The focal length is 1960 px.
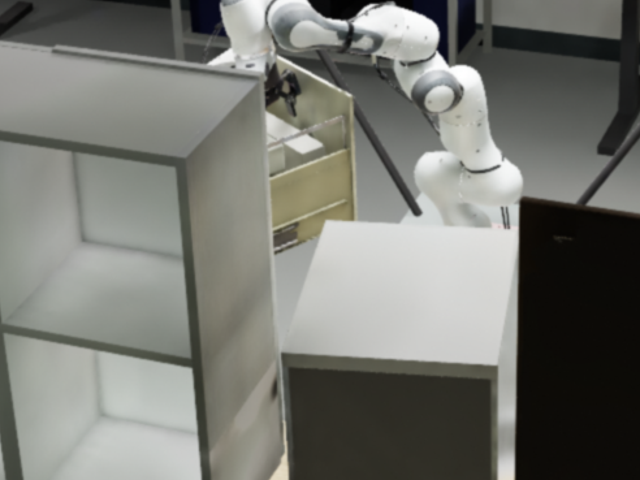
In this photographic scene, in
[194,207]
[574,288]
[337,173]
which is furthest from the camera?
[337,173]

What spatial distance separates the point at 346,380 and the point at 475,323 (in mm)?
253

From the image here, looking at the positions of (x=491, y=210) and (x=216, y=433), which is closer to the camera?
(x=216, y=433)

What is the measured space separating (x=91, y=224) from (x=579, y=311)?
3.268 ft

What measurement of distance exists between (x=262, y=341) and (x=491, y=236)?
2.005 feet

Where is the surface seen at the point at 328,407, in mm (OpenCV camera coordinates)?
(15, 296, 3450)

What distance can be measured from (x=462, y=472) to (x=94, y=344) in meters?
0.74

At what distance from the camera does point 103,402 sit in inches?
141.61

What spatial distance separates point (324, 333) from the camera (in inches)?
135.96

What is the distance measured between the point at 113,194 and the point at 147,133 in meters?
0.39

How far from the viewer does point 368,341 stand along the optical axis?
3.42 meters

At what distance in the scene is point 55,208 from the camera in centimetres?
331.6

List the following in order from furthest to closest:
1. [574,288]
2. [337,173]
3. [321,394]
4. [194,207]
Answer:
[337,173]
[321,394]
[194,207]
[574,288]

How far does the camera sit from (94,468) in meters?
3.47

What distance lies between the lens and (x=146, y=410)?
3.57 meters

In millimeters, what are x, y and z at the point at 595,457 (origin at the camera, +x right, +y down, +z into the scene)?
(407, 321, 2893)

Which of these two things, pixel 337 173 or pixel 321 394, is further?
pixel 337 173

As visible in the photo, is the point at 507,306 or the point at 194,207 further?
the point at 507,306

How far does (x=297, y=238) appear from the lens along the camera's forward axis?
419.2 cm

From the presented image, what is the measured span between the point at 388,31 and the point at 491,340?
0.97m

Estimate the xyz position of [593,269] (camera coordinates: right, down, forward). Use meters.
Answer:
(0.383, 0.042, 2.736)

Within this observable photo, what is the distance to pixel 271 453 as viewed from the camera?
135.67 inches

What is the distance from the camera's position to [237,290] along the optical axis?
3.18 metres
